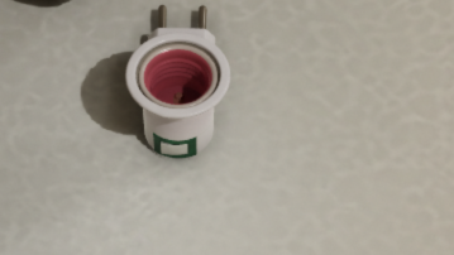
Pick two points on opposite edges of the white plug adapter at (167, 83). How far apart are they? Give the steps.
Physical size: about 4.6 cm
Edges: (133, 97), (227, 61)
Size in pixels = sqrt((227 - 133)^2 + (97 - 61)^2) = 101 px
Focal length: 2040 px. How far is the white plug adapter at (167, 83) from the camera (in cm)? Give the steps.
Distance from the camera = focal length * physical size / size in pixels = 2040 * 4.6 / 101 = 92.9 cm
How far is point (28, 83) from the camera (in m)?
0.973
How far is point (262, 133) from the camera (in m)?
0.955
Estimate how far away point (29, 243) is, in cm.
92.2
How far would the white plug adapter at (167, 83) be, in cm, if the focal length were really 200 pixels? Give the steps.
Distance from the camera = focal length * physical size / size in pixels = 200 * 4.6 / 101 = 9.1 cm
